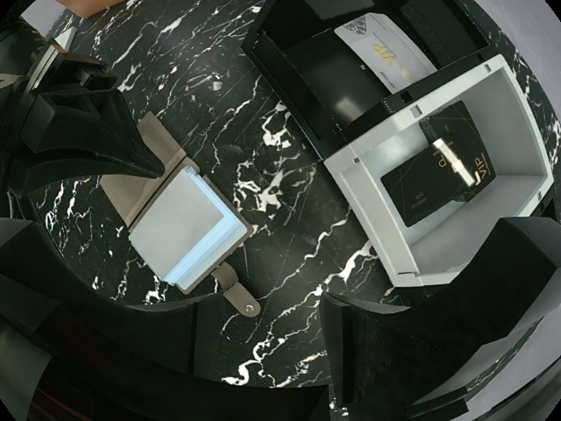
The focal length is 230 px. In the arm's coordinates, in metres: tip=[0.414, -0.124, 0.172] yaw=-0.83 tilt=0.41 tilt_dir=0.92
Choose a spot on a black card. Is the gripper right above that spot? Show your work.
Black card: at (450, 163)
Where the gripper would land: (284, 248)
Error right in the picture ≈ 0.149 m
Error up in the picture ≈ 0.080 m
Picture right, in the arm's axes = (cos(yaw), sin(yaw)) = (cos(-0.83), sin(-0.83)) = (0.675, -0.738)
Picture up, in the arm's axes = (-sin(yaw), cos(yaw)) = (0.738, 0.675)
Move = error right × picture right + error up × picture up = 0.149 × (0.675, -0.738) + 0.080 × (0.738, 0.675) = (0.160, -0.056) m
Target = tip + move = (0.414, -0.124) + (0.160, -0.056) = (0.574, -0.180) m
Distance to move = √(0.160² + (-0.056)²) = 0.170 m
Lined up (within 0.02 m)? 0.170 ≥ 0.02, so no
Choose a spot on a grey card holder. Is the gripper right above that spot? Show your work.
Grey card holder: at (203, 227)
Where the gripper would land: (284, 248)
Error right in the picture ≈ -0.067 m
Error up in the picture ≈ 0.020 m
Picture right, in the arm's axes = (cos(yaw), sin(yaw)) = (cos(-0.83), sin(-0.83)) = (0.675, -0.738)
Picture up, in the arm's axes = (-sin(yaw), cos(yaw)) = (0.738, 0.675)
Move = error right × picture right + error up × picture up = -0.067 × (0.675, -0.738) + 0.020 × (0.738, 0.675) = (-0.030, 0.063) m
Target = tip + move = (0.414, -0.124) + (-0.030, 0.063) = (0.384, -0.061) m
Distance to move = √((-0.030)² + 0.063²) = 0.070 m
Lined up (within 0.02 m)? 0.070 ≥ 0.02, so no
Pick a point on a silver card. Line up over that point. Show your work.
Silver card: at (365, 37)
Where the gripper would land: (284, 248)
Error right in the picture ≈ 0.077 m
Error up in the picture ≈ 0.202 m
Picture right, in the arm's axes = (cos(yaw), sin(yaw)) = (cos(-0.83), sin(-0.83)) = (0.675, -0.738)
Picture up, in the arm's axes = (-sin(yaw), cos(yaw)) = (0.738, 0.675)
Move = error right × picture right + error up × picture up = 0.077 × (0.675, -0.738) + 0.202 × (0.738, 0.675) = (0.201, 0.080) m
Target = tip + move = (0.414, -0.124) + (0.201, 0.080) = (0.615, -0.044) m
Distance to move = √(0.201² + 0.080²) = 0.216 m
Already lined up (within 0.02 m)? 0.216 ≥ 0.02, so no
